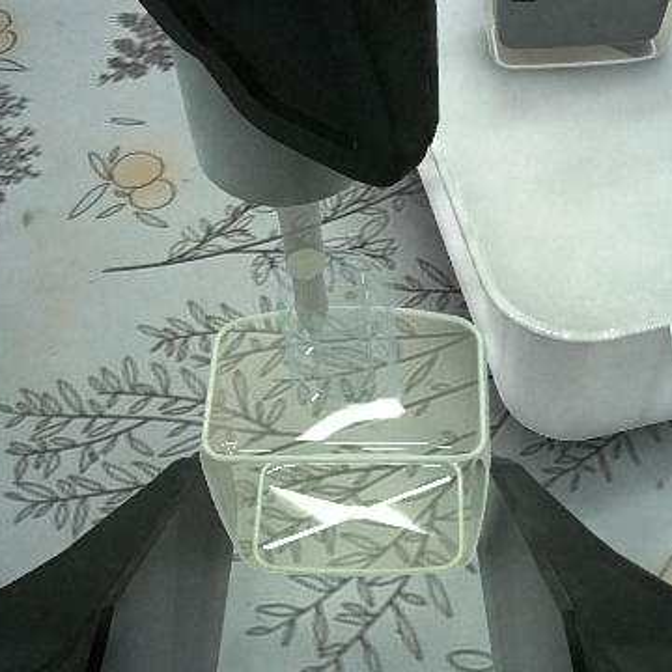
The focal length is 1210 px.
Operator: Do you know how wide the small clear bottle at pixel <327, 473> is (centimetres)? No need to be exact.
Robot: It's about 3 centimetres across.
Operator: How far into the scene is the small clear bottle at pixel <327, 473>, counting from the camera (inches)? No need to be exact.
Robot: That's 5 inches.
